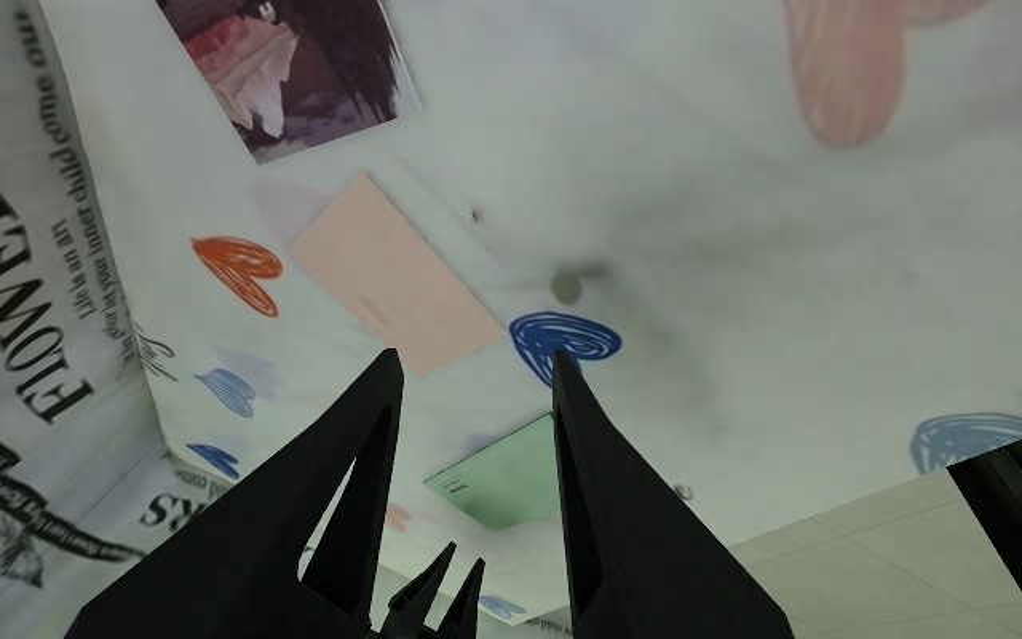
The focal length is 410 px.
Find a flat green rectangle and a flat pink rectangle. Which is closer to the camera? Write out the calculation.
Flat green rectangle: at (500, 500), depth: about 43.3 cm
Flat pink rectangle: at (409, 283), depth: about 29.3 cm
Compare the depths: 29.3 < 43.3
Closer to the camera: flat pink rectangle
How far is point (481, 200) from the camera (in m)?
0.24
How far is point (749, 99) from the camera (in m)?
0.18
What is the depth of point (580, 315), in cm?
27.3
